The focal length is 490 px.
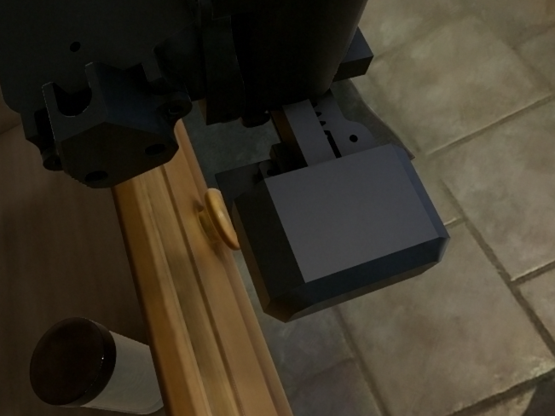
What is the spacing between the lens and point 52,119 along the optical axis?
115 millimetres

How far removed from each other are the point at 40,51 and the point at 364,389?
0.875 metres

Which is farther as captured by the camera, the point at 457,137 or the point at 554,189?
the point at 457,137

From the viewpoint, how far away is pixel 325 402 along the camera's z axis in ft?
2.954

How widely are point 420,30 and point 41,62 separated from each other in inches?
48.41

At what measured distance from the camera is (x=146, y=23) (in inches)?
5.08

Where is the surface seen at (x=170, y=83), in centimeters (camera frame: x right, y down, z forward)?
(-2.8, -3.3, 13.0)

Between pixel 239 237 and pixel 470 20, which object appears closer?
pixel 239 237

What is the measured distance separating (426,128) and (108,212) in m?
0.859

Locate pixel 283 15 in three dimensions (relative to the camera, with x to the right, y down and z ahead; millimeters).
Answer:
(2, -50, 126)

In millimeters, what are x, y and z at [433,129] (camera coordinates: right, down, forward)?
(344, -174, 1087)

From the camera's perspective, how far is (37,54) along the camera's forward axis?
133 mm

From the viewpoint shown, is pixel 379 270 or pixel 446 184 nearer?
pixel 379 270

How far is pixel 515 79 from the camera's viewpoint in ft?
3.565

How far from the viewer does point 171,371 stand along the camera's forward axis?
0.194 meters

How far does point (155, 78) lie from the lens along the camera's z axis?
12.4cm

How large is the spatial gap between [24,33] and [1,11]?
1.3cm

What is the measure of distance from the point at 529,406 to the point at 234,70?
0.882 m

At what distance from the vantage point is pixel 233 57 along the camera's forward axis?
5.23 inches

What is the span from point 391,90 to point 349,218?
3.555ft

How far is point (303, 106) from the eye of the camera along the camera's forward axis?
0.539 feet

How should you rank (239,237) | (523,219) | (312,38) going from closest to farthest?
(312,38) < (239,237) < (523,219)

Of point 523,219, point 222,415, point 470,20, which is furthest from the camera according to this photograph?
point 470,20
